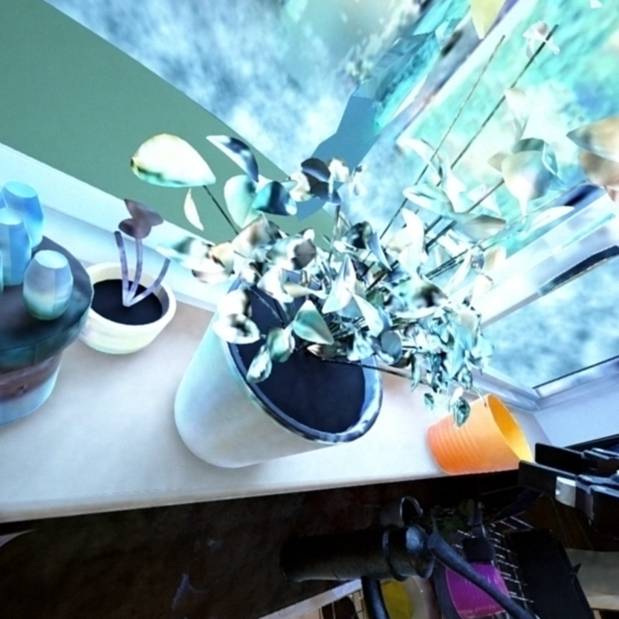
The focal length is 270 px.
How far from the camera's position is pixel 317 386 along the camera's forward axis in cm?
12.5

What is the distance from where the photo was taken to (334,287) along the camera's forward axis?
0.07 metres

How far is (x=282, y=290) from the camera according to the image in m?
0.08

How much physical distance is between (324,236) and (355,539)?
1.174 ft

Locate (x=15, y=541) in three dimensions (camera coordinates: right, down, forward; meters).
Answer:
(-0.283, 0.227, 0.259)

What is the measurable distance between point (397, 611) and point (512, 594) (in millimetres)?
282

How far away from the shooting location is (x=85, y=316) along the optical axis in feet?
0.31

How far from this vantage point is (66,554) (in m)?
0.27

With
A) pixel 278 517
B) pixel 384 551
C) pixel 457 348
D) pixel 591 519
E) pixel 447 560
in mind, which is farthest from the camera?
pixel 278 517

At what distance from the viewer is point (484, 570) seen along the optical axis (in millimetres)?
436

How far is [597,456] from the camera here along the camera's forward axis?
23.6 centimetres

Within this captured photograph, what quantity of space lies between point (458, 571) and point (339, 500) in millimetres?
293

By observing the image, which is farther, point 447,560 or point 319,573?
point 319,573

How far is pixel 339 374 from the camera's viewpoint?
0.14 meters

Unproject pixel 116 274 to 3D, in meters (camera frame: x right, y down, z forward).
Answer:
(-0.109, -0.018, 0.161)

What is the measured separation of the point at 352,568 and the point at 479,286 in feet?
1.23

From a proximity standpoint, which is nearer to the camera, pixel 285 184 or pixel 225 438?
pixel 285 184
